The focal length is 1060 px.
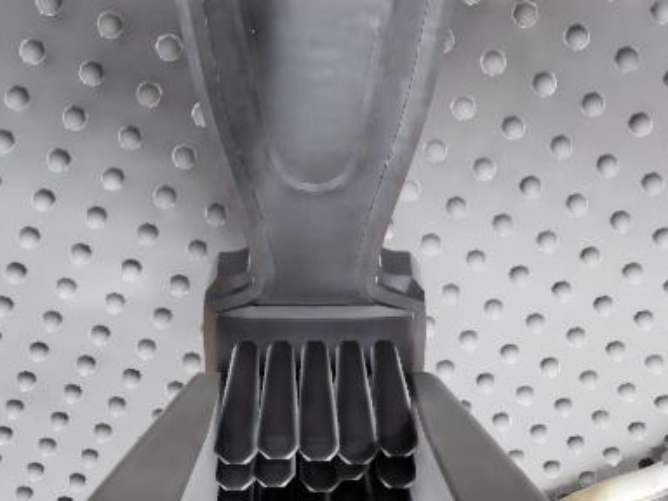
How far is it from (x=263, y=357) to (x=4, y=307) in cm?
7.6

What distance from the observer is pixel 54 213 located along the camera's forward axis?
15.9 cm

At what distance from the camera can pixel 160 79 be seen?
14.4cm

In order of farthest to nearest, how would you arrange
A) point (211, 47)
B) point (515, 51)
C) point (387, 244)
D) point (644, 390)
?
1. point (644, 390)
2. point (387, 244)
3. point (515, 51)
4. point (211, 47)

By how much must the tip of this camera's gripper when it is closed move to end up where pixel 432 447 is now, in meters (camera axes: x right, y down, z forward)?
(0.010, -0.001, -0.025)

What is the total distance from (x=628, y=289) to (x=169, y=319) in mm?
75

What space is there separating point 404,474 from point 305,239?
24mm

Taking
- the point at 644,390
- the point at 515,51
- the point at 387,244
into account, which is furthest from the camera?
the point at 644,390

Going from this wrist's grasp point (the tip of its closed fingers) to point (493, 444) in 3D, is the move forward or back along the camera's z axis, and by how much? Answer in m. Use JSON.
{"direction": "back", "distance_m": 0.024}

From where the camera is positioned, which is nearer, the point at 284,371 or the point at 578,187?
the point at 284,371

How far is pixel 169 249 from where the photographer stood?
0.165 metres

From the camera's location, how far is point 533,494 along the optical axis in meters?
0.081

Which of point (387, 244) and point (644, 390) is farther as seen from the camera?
point (644, 390)

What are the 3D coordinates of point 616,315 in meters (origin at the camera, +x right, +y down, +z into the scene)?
(0.047, 0.011, 0.176)

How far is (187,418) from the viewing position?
96 mm

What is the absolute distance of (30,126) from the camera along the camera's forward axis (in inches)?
5.87

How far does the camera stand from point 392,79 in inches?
3.45

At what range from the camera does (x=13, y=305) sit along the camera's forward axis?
0.171 meters

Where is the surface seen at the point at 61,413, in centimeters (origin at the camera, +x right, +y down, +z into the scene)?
(-4.9, 2.9, 18.9)

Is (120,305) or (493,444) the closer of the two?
(493,444)

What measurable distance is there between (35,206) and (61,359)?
1.39 inches

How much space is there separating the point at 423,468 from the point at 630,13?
0.244ft

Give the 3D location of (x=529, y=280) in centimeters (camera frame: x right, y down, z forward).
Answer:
(3.2, 0.5, 17.1)

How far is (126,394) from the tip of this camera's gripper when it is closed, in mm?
80

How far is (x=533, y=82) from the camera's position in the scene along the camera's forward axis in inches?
5.73

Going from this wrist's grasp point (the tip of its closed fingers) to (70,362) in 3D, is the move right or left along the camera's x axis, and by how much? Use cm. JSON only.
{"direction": "left", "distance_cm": 4.3}

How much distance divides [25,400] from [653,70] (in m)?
0.118
